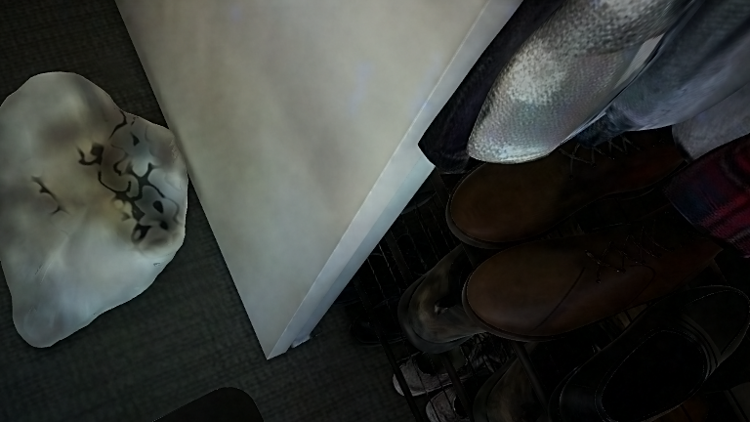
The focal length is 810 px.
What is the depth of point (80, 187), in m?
1.26
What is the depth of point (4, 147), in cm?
125.2
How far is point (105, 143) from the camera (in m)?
1.28
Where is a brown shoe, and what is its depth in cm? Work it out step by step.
Pixel: (541, 282)
Edge pixels: (581, 234), (604, 320)
Span in the image = √((604 − 581)² + (320 − 234)²) = 89 px
Physical span ≈ 9.5 cm
Depth = focal length × physical span / span in the image = 810 × 9.5 / 89 = 86.5 cm
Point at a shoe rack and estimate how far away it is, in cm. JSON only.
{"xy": [394, 361], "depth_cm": 127.2}
